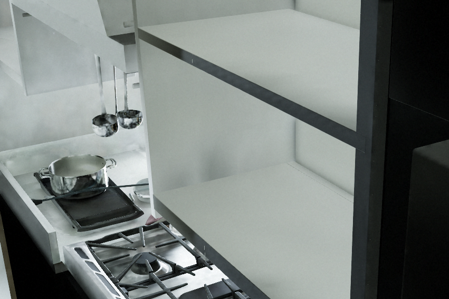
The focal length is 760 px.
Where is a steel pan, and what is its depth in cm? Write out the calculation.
Position in the image: (75, 169)
Edges: (50, 178), (116, 165)
Apparent size = √((116 - 50)² + (178 - 165)²) = 67 px
Physical size ≈ 22.6 cm
Distance = focal length · physical size / apparent size = 760 · 22.6 / 67 = 256.4 cm
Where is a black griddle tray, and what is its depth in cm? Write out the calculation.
Position in the image: (111, 200)
Edges: (63, 216), (133, 202)
Apparent size = √((133 - 63)² + (216 - 202)²) = 71 px
Physical size ≈ 23.1 cm
Distance = focal length · physical size / apparent size = 760 · 23.1 / 71 = 247.3 cm
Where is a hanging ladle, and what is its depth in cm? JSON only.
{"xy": [104, 129], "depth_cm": 209.3}
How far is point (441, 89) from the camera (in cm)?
65.2
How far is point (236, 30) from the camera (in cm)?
119.5
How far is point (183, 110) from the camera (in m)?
1.323
